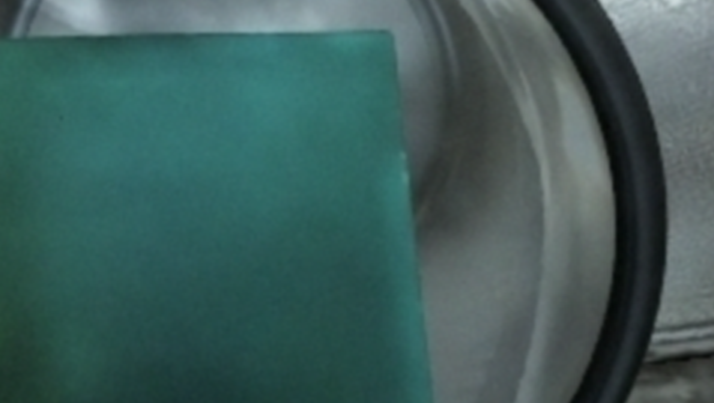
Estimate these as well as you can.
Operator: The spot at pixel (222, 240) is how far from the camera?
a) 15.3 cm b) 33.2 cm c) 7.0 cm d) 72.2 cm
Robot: a)
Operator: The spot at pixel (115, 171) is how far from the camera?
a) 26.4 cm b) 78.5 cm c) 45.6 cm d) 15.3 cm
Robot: d)
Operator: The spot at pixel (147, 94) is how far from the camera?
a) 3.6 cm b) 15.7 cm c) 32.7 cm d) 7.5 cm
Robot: b)
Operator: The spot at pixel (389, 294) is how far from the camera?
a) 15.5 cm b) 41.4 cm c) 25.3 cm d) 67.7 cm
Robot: a)
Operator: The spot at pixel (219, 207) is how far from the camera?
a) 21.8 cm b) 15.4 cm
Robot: b)
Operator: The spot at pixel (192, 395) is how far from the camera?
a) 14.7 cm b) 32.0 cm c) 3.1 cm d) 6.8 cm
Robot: a)
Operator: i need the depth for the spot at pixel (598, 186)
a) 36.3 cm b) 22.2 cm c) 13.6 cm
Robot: b)
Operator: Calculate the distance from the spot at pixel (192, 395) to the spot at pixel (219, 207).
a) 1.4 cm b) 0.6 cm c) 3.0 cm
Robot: c)
